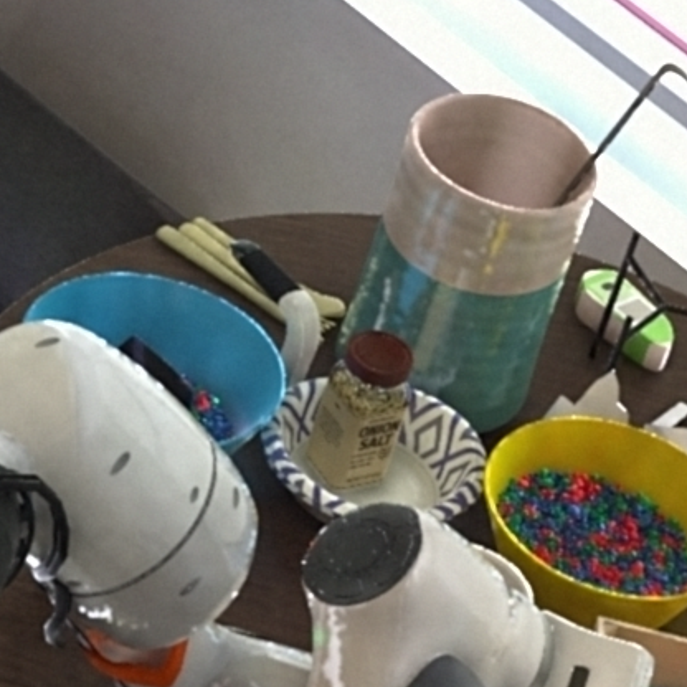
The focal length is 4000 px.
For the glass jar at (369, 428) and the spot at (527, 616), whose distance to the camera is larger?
the glass jar at (369, 428)
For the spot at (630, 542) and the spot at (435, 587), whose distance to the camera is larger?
the spot at (630, 542)
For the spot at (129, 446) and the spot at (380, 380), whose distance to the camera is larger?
the spot at (380, 380)
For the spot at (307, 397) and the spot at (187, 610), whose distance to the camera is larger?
the spot at (307, 397)
